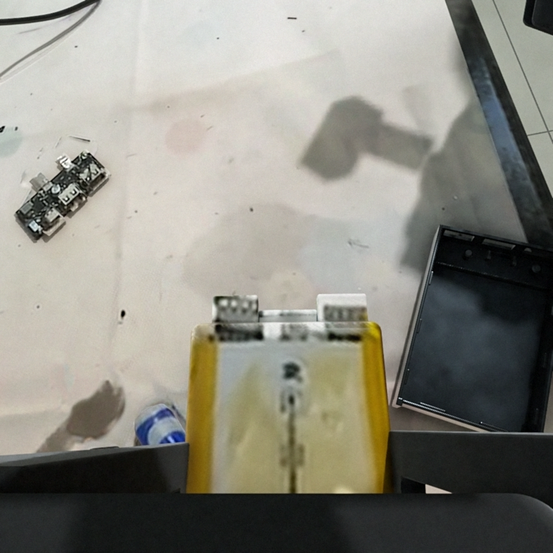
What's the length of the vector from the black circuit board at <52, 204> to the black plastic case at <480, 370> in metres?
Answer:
0.268 m.
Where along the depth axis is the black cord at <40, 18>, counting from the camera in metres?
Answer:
0.310 m.
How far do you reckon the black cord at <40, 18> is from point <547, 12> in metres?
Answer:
0.328 m.
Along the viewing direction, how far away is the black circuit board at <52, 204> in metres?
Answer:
0.273 m.
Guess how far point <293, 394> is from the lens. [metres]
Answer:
0.110 m.
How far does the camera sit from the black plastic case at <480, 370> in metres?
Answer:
0.201 m.
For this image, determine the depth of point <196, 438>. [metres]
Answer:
0.106 m.
